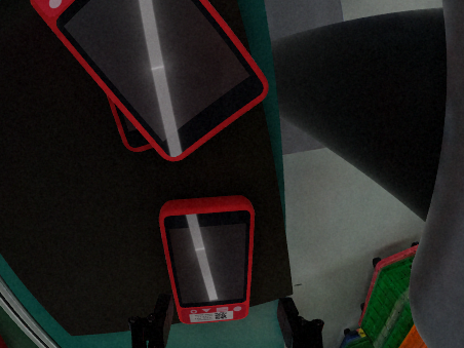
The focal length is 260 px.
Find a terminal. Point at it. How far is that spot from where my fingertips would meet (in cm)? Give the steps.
Where the fingertips would meet: at (226, 305), depth ≈ 16.5 cm
Terminal: at (221, 224), depth ≈ 16.8 cm
Forward = object depth − fingertip depth = 16.8 − 16.5 = 0.3 cm
Right of the fingertips ≈ -0.3 cm
Down from the fingertips ≈ -5.5 cm
Total distance = √(forward² + right² + down²) = √(0.3² + (-0.3)² + (-5.5)²) = 5.5 cm
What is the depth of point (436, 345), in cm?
6.3
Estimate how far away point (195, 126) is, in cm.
11.7
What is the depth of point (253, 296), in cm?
23.5
